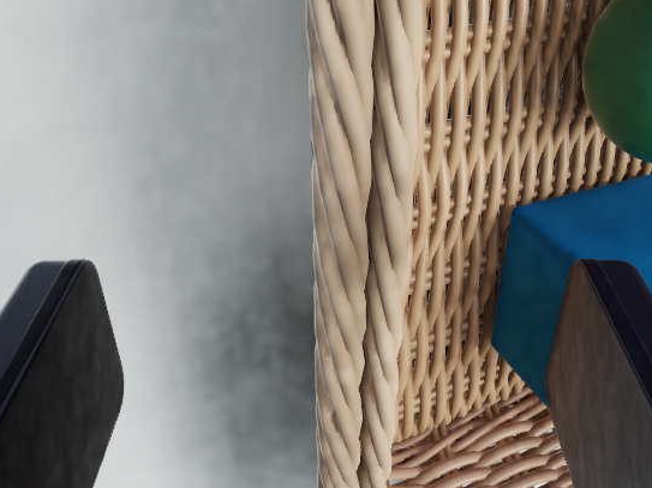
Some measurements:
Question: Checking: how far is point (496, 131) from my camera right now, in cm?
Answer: Its depth is about 16.8 cm.

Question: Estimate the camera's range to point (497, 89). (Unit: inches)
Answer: The camera is 6.4 in from point (497, 89).

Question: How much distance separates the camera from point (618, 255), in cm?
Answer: Depth: 16.1 cm.

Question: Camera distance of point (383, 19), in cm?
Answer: Approximately 8.3 cm.

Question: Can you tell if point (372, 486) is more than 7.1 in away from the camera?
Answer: No

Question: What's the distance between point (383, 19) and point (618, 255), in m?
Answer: approx 0.105 m

